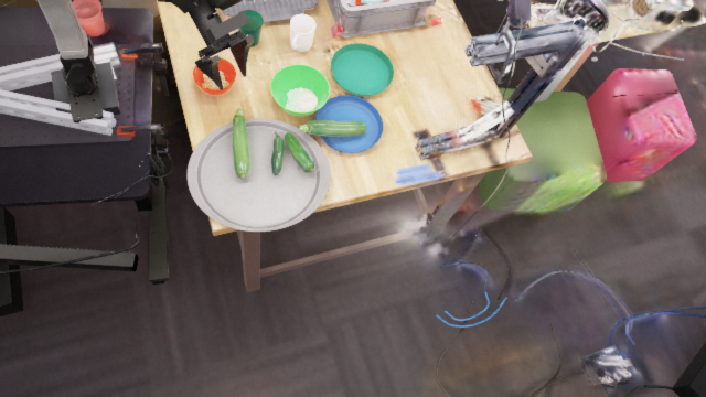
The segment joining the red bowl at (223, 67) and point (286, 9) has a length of 0.3 metres.
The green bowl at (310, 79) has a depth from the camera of 1.5 metres.
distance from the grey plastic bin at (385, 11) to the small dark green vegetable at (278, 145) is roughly 0.5 metres
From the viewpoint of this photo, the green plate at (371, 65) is 1.6 metres away.
